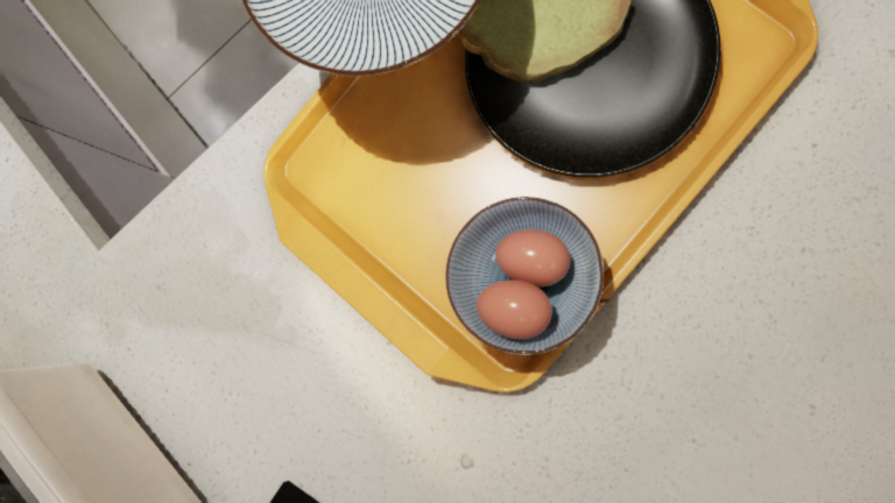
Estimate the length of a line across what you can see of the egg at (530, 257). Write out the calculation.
Physical size ≈ 5.6 cm
Edges: (495, 257), (569, 257)
Size in the image = 569 − 495 = 74 px
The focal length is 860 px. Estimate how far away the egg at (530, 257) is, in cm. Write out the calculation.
Depth = focal length × physical size / size in the image = 860 × 5.6 / 74 = 65.1 cm
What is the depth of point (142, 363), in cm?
75.1
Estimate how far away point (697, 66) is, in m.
0.671
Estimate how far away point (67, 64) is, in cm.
122.2
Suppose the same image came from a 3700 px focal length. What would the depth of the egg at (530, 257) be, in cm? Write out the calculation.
Depth = focal length × physical size / size in the image = 3700 × 5.6 / 74 = 280.0 cm
